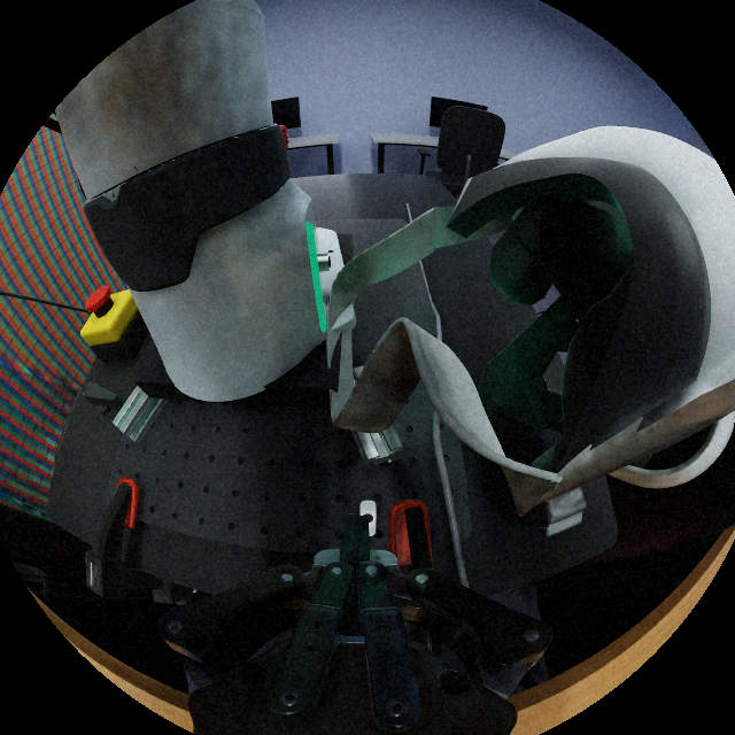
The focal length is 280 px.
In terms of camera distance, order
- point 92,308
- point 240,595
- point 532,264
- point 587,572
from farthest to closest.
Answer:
point 587,572
point 92,308
point 532,264
point 240,595

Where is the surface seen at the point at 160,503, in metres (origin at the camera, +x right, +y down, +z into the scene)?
(-0.165, 0.108, 0.161)

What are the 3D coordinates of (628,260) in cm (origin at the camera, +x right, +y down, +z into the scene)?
(10.9, -4.5, 7.4)

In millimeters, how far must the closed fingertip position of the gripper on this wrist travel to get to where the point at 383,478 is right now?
55

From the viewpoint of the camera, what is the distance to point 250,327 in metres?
0.144

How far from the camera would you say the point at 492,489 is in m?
0.183

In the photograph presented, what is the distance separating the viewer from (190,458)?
18.6cm

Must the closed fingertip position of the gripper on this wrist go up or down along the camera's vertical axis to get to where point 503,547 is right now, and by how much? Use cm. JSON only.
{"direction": "down", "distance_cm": 4.7}

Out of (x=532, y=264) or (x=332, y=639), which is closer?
(x=332, y=639)

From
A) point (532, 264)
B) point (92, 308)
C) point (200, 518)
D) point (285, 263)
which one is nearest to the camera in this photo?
point (532, 264)

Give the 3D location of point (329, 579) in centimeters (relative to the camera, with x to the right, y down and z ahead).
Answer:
(-1.4, 7.7, 8.1)

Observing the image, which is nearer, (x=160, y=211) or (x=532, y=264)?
(x=160, y=211)

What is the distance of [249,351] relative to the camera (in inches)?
5.97

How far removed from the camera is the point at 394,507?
16.2 centimetres

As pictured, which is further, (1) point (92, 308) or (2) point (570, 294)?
(1) point (92, 308)

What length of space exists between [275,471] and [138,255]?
162 millimetres

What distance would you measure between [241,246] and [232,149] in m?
0.047

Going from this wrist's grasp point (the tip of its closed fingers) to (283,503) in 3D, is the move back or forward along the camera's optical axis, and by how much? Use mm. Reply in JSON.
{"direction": "forward", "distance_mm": 40}

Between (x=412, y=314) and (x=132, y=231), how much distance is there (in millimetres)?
250

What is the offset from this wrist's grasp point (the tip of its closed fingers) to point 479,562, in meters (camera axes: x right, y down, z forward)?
(0.085, 0.053, 0.023)

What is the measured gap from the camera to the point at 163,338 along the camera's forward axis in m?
0.132

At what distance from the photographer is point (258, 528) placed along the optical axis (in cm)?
15.9

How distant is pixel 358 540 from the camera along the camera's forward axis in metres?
0.108

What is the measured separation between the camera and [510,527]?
0.551 feet

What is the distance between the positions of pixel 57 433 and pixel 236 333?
32.64 inches

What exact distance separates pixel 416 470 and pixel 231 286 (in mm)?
165

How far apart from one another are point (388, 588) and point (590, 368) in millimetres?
104
